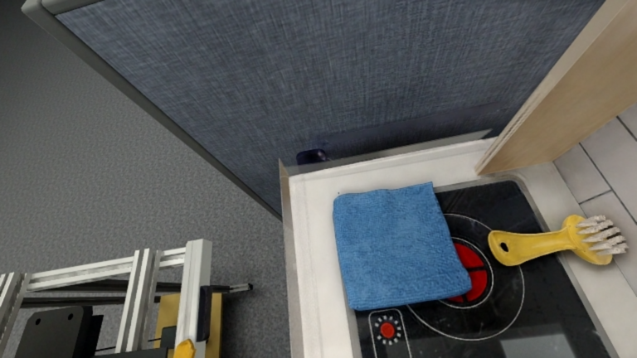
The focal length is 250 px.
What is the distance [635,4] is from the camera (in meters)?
0.109

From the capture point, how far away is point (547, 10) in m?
0.237

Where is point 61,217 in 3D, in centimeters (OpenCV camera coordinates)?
(-123.0, 18.5, 118.2)

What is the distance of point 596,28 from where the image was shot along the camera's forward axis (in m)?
0.122

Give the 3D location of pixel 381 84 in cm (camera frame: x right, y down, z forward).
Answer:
(7.5, -11.3, 29.4)

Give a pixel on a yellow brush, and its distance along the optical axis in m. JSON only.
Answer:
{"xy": [592, 246], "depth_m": 0.203}

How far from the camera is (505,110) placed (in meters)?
0.373

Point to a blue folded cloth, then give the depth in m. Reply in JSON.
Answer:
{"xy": [379, 270], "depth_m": 0.230}

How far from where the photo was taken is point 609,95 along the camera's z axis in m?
0.163

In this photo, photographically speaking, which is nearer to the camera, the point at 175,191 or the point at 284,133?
the point at 284,133

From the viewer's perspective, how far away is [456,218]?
0.244 metres

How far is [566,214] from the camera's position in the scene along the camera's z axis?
231 mm

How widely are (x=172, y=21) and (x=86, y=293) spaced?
1.276 meters

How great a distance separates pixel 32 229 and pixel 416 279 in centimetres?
175.5

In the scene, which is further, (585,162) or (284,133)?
(284,133)

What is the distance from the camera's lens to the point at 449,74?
295 millimetres

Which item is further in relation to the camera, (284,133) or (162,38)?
(284,133)

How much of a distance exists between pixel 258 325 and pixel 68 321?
67.0 centimetres

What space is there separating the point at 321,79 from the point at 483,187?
205mm
